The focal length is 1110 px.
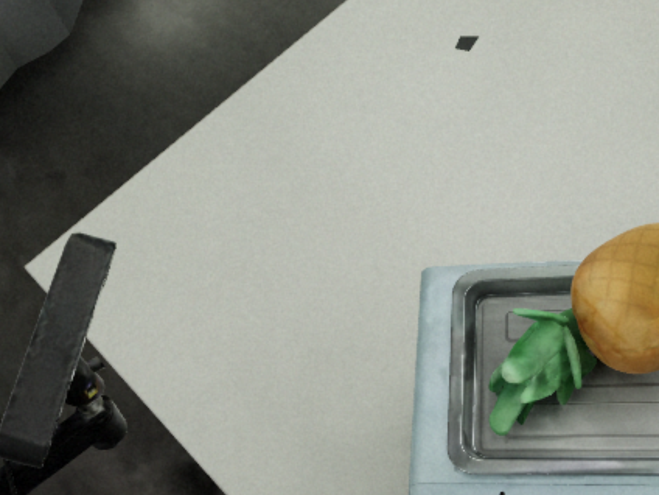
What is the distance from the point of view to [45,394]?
0.739 meters

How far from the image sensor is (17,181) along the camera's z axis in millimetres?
2320

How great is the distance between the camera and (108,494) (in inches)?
73.07

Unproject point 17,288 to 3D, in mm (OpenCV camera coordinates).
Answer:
(-610, 81, 2156)

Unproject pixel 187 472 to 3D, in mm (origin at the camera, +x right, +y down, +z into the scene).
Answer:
(-238, 375, 1843)

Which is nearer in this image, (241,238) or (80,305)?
(80,305)

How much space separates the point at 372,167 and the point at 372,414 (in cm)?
27.2

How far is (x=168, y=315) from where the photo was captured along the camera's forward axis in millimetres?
1076

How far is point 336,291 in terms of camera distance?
1.044 meters

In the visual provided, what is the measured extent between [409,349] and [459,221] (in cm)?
14.1

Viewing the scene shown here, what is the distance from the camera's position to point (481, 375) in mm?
741

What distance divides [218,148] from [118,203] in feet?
0.395

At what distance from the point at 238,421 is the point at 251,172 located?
283 mm

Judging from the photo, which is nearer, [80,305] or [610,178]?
[80,305]

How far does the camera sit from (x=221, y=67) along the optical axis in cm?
235.8

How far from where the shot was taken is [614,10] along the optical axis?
115.4 centimetres

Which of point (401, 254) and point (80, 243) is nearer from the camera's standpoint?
point (80, 243)
